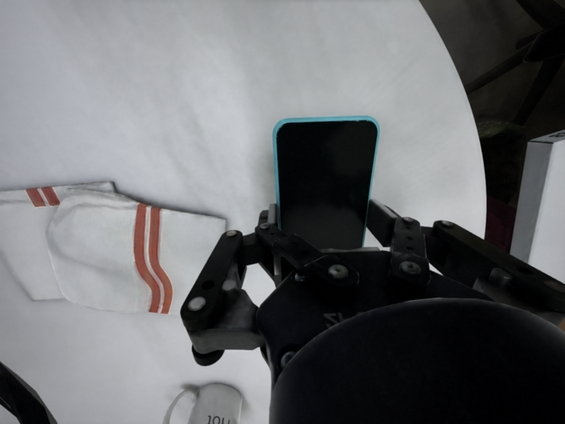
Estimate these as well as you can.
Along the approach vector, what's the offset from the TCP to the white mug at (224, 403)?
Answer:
0.028 meters
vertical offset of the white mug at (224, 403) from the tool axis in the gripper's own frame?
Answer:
Down by 0.356 meters
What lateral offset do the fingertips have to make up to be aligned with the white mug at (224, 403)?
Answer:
Left by 0.124 meters
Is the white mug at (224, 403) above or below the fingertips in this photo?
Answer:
Below
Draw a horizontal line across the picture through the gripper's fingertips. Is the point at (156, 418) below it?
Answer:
Yes
